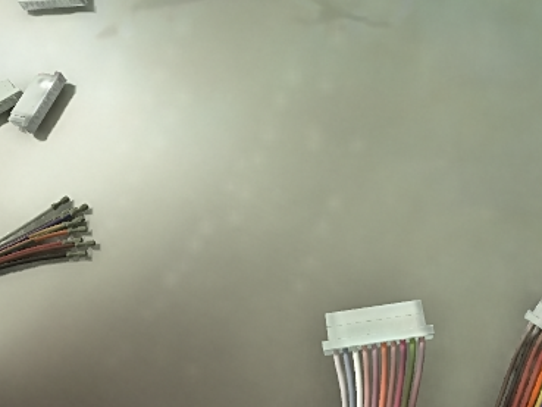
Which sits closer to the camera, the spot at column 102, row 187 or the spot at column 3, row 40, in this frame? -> spot at column 102, row 187
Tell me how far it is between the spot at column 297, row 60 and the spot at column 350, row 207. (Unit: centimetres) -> 6.3
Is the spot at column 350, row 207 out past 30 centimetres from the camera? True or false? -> False.
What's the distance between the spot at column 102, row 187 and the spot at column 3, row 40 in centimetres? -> 8.1
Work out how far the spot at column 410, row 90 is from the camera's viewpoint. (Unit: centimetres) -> 18.1
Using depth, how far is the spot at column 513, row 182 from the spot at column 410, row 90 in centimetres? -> 4.9
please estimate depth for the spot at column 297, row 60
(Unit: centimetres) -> 19.5
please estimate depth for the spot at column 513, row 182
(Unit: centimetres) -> 15.7
